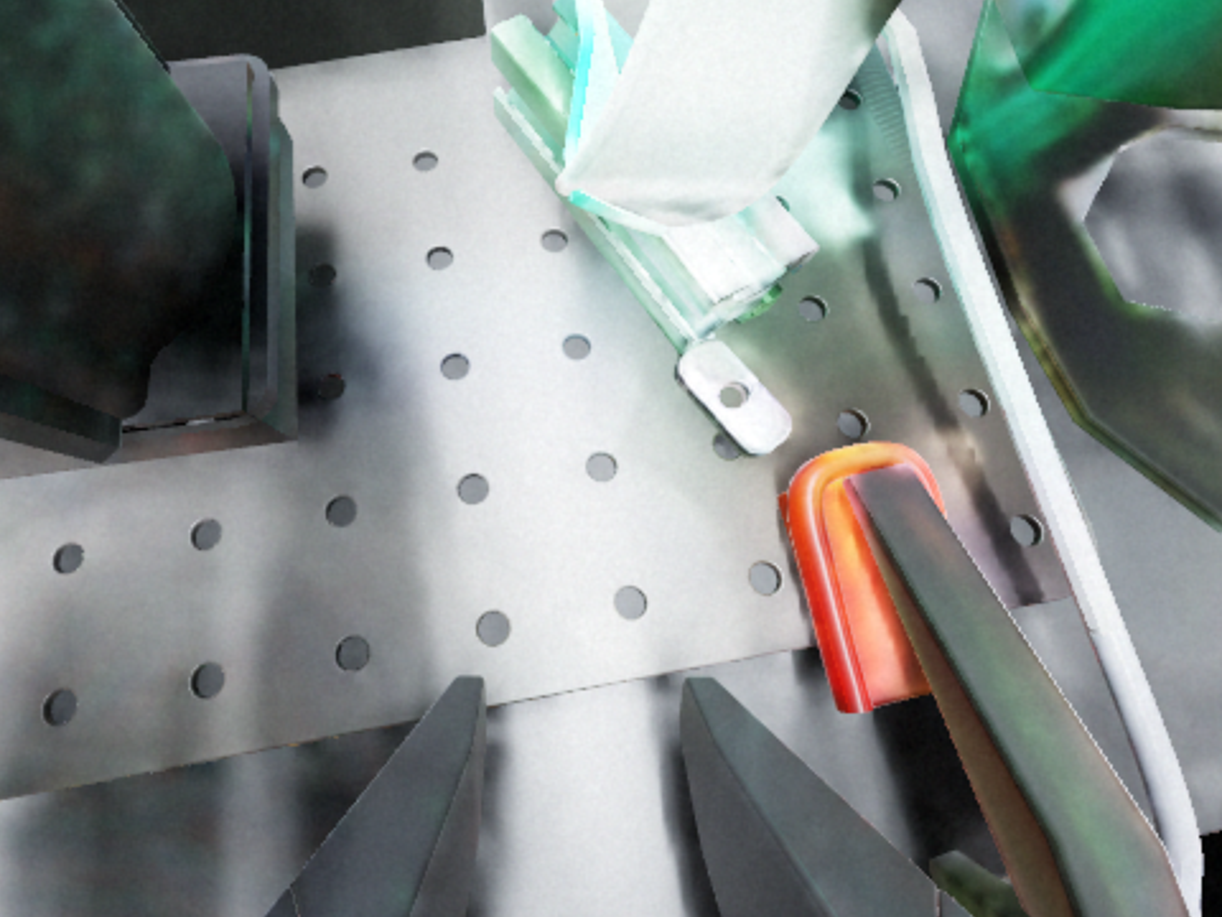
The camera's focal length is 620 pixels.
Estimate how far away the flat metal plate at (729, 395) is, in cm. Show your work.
Real size ~ 2.5 cm
Edges: (688, 349), (775, 447)
Size in pixels = sqrt((775 - 688)**2 + (447 - 349)**2) = 131 px
Distance from the camera = focal length * real size / size in pixels = 620 * 2.5 / 131 = 11.8 cm
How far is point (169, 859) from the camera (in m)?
0.112
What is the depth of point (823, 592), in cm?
10.5
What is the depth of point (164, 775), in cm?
11.6
